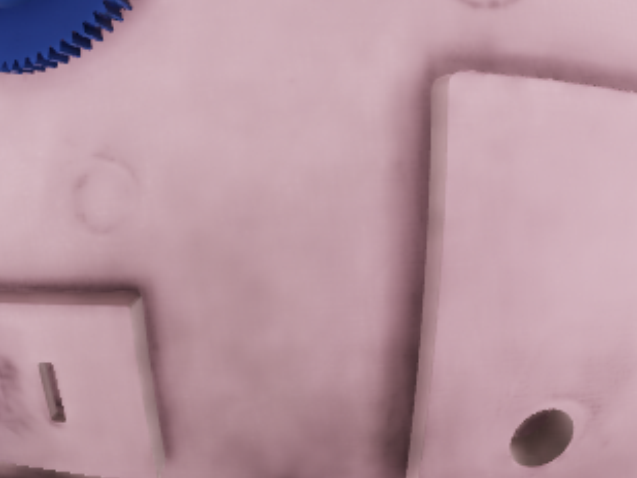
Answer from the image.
Okay, the spot at [405, 396] versus the spot at [516, 215]: which one's closer to the camera? Tell me briefly.

The spot at [516, 215], it seems.

what is distance between the spot at [95, 60] and the spot at [633, 83]
Tell me briefly.

Around 0.126 metres.

Find the depth of the spot at [120, 386]. Tell me briefly.

It's 0.108 metres away.

